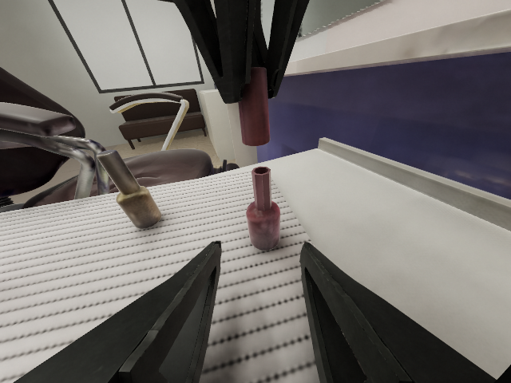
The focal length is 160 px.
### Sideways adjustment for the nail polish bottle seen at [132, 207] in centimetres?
11.8 left

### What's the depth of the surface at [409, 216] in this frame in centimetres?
15.4

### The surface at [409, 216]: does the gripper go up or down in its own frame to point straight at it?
down

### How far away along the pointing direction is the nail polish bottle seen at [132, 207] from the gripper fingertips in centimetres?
4.9

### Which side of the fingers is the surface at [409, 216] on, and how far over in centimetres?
14.6 right

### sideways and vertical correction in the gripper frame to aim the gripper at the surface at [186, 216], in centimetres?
8.1 left, 2.7 down

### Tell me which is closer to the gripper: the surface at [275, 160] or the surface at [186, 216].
surface at [186, 216]

